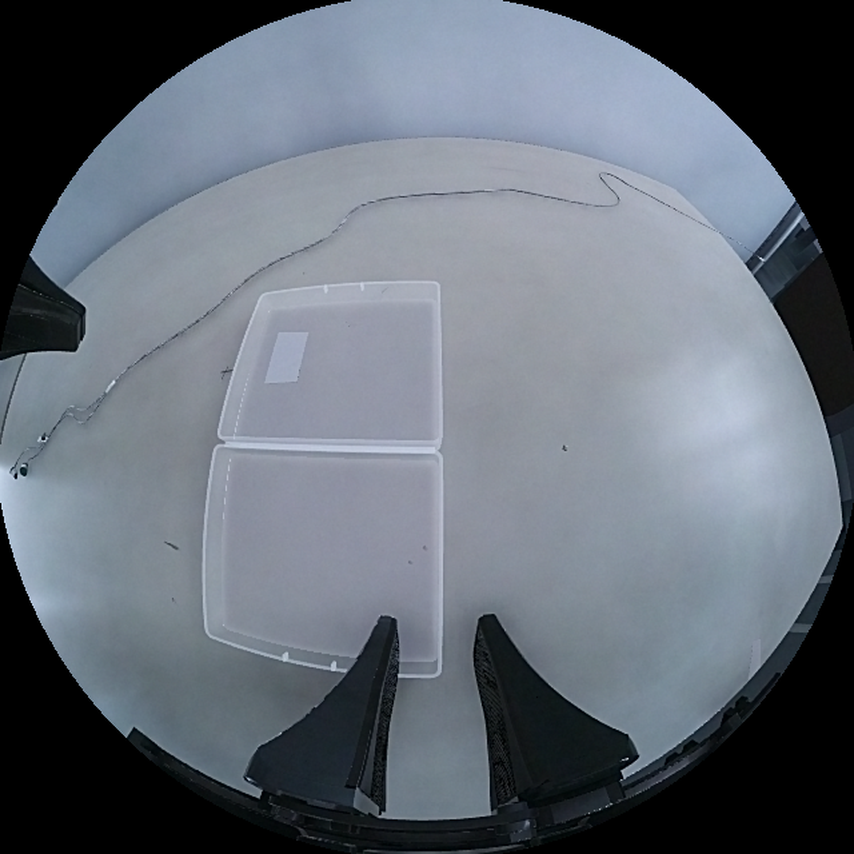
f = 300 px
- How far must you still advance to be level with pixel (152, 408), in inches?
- 2.5 inches.
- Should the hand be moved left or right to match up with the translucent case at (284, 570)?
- Left.
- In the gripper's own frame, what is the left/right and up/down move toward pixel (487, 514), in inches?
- 0.9 inches to the right; 1.3 inches up.
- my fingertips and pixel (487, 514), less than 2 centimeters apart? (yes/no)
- No.
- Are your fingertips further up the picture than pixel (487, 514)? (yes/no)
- No.
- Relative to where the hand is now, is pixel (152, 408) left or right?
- Left.
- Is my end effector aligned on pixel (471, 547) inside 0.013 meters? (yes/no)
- No.
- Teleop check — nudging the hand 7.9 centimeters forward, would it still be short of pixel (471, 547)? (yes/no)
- No.
